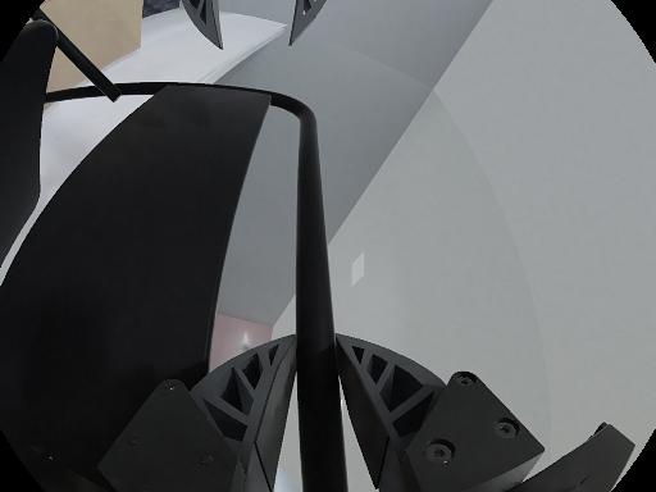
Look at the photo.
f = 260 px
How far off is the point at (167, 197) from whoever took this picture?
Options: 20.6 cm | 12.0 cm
12.0 cm

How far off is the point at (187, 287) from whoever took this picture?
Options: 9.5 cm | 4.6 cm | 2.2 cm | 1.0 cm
9.5 cm

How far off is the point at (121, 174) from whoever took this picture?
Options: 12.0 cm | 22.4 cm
12.0 cm

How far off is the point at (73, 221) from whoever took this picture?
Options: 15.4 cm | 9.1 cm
9.1 cm

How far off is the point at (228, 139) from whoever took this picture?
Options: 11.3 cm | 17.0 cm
17.0 cm

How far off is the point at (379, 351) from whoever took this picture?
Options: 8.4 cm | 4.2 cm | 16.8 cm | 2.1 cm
8.4 cm

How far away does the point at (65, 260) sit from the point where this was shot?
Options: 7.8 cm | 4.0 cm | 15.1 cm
7.8 cm

